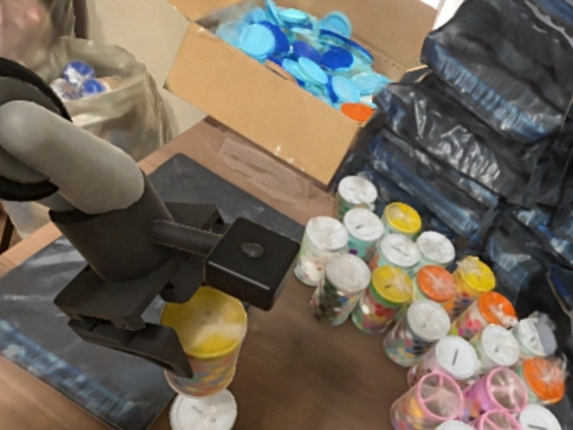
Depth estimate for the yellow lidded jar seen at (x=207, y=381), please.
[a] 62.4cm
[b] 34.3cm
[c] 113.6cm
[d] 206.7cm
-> b
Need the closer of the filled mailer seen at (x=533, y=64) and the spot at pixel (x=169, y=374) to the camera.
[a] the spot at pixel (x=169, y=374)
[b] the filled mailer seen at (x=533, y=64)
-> a
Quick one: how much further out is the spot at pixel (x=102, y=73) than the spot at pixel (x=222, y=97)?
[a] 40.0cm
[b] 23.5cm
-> a
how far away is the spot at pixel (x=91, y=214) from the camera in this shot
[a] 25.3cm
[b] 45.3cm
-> a
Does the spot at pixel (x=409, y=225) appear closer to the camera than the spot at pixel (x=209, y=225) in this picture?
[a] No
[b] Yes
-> a
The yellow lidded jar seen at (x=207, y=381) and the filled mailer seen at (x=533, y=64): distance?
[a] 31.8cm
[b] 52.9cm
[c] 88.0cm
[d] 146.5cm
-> b
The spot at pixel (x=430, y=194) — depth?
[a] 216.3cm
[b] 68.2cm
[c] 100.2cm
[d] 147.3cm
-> b
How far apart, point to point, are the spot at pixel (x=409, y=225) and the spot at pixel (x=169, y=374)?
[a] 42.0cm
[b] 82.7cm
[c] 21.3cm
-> a
